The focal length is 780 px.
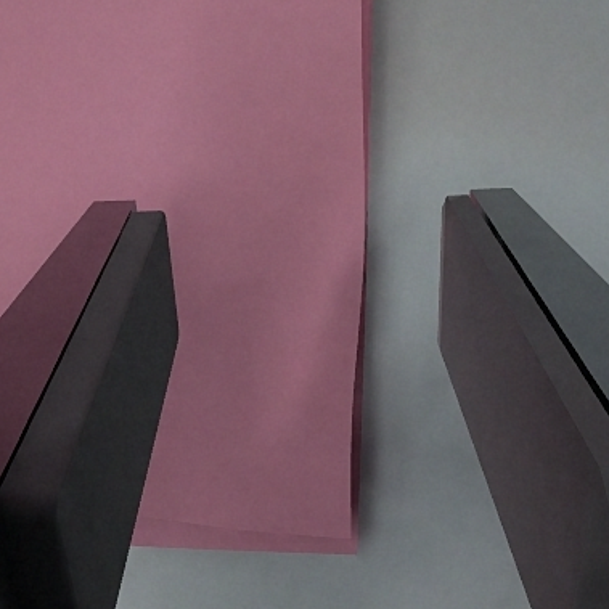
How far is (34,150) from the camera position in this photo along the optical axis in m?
0.12

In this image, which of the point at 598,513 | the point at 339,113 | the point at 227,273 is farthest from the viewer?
the point at 227,273

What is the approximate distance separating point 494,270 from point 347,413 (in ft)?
0.32

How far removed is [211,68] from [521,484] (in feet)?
0.27

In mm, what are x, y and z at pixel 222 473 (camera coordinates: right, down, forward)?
(-18, 36, 167)

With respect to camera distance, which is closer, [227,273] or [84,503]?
[84,503]

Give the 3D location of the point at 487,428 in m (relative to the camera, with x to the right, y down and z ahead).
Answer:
(0.014, 0.010, 0.061)

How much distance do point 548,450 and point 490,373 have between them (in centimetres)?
1.4

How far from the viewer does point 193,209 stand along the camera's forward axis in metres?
0.13

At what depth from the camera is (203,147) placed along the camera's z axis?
0.400ft

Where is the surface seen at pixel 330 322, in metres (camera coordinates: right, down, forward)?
(0.005, 0.003, 0.141)

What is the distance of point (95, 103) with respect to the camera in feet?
0.39

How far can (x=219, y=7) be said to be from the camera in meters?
0.11

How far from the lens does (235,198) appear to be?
12.7 centimetres

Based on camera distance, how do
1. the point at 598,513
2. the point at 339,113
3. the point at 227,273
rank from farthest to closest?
the point at 227,273 → the point at 339,113 → the point at 598,513

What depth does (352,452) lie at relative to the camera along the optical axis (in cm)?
16.6

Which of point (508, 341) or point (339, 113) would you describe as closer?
point (508, 341)

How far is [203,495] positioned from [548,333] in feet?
0.44

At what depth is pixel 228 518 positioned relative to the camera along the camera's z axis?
17.7 cm

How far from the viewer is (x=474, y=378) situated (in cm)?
6.4

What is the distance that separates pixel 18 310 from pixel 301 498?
0.12 meters

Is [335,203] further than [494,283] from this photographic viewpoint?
Yes

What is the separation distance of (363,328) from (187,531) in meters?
0.08
